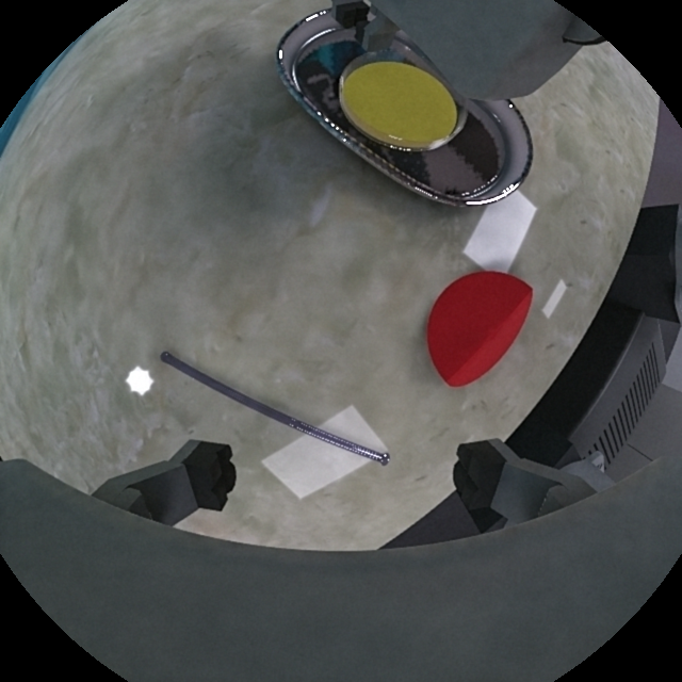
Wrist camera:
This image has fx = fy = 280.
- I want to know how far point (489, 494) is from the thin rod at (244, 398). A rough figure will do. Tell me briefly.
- That's roughly 6 in.
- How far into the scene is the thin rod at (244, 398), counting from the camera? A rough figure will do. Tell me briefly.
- That's 7 in.
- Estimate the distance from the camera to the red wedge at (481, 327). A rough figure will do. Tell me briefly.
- Approximately 6 in.
